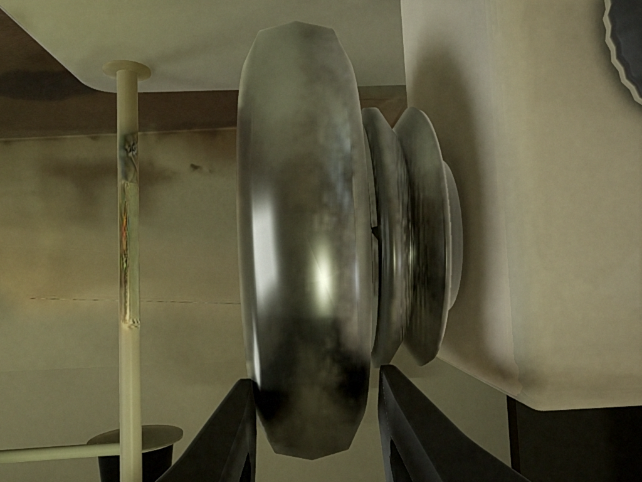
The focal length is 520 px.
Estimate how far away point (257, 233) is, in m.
0.094
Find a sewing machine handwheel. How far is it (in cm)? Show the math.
Location: (373, 263)
Endpoints: (343, 47), (356, 431)
Apparent size = sqrt((356 - 343)**2 + (431 - 47)**2) = 384 px
Physical size ~ 8.3 cm
Distance from the camera = focal length * physical size / apparent size = 520 * 8.3 / 384 = 11.2 cm
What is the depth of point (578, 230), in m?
0.108
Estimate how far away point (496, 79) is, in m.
0.114
